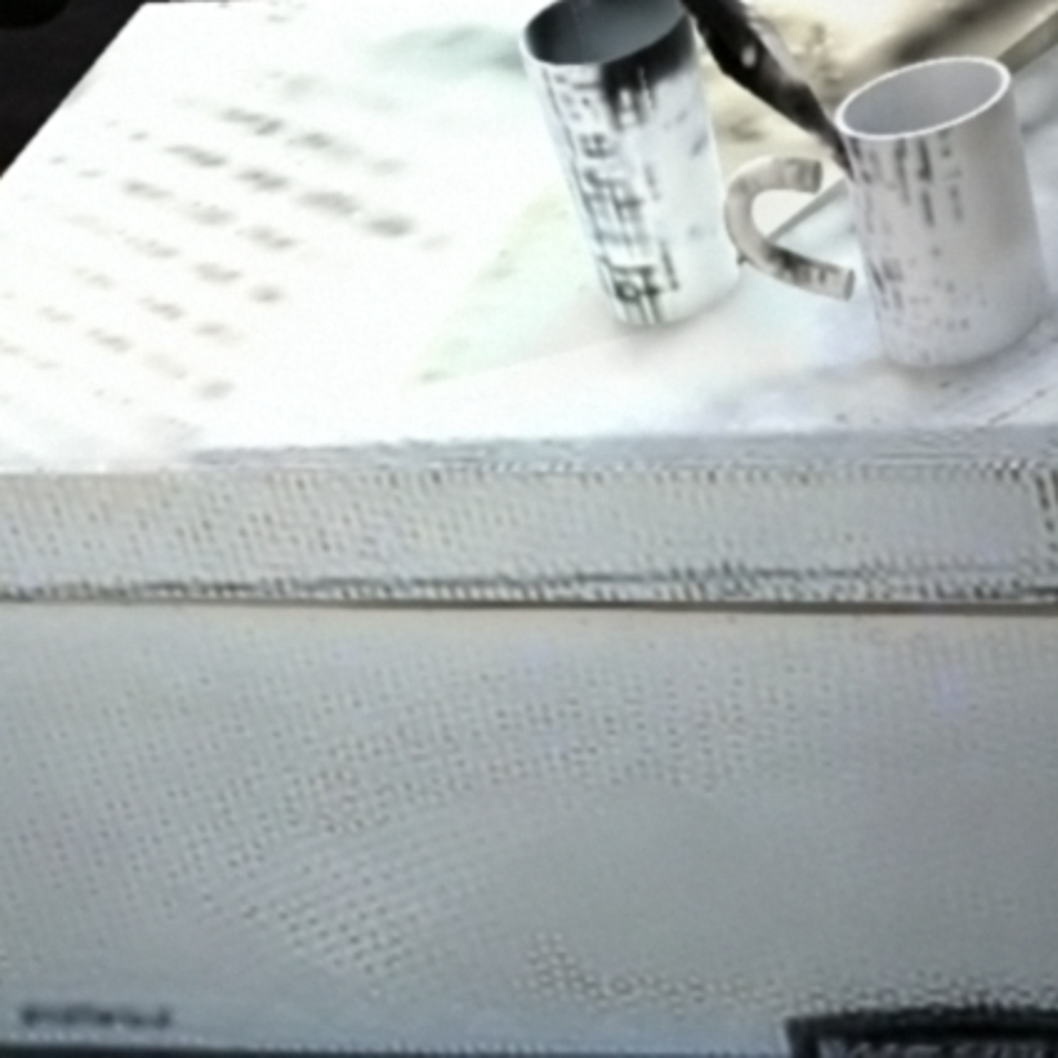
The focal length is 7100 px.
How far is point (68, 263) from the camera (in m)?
2.48
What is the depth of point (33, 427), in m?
2.38
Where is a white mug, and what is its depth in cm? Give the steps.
Position in the image: (939, 190)
Endpoints: (915, 65), (974, 361)
Size in pixels = sqrt((974 - 915)**2 + (361 - 65)**2) = 302 px
Physical size ~ 9.7 cm
Depth = focal length * physical size / size in pixels = 7100 * 9.7 / 302 = 228.0 cm
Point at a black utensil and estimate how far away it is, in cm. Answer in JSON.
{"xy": [752, 38], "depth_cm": 221.8}
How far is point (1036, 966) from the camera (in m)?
2.32
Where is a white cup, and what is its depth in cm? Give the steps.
Position in the image: (627, 203)
Endpoints: (561, 176), (710, 127)
Size in pixels = sqrt((710 - 561)**2 + (176 - 127)**2) = 157 px
Physical size ~ 5.1 cm
Depth = focal length * physical size / size in pixels = 7100 * 5.1 / 157 = 230.6 cm
